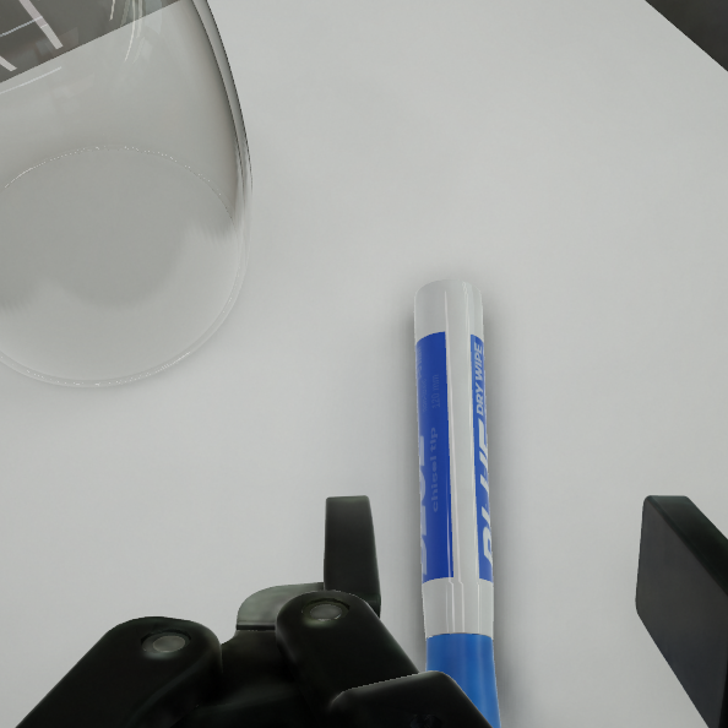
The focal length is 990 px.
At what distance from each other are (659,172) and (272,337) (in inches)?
5.18

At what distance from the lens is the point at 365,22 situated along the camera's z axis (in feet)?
1.071

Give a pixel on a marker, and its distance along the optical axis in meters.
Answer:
(449,368), 0.251 meters

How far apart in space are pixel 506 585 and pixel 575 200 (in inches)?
4.75

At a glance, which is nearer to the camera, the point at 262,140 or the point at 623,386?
the point at 623,386

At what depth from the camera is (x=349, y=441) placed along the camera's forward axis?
0.261 metres

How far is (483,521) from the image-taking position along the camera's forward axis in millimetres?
237

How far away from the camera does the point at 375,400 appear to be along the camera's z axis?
0.874 feet

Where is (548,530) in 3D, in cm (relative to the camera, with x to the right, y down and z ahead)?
(4.7, 4.3, 25.3)

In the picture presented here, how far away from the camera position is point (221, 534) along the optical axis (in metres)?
0.248

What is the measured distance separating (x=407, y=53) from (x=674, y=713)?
21.2 cm

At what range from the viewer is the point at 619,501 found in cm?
25.7

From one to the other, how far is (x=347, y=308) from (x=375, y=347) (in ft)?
0.048

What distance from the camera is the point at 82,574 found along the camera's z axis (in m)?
0.242

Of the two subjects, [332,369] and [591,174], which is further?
[591,174]

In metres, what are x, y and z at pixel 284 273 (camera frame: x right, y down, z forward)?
(-0.023, -0.026, 0.282)

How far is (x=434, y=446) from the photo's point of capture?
244mm

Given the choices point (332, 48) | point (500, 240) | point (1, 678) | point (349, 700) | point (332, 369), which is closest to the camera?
point (349, 700)
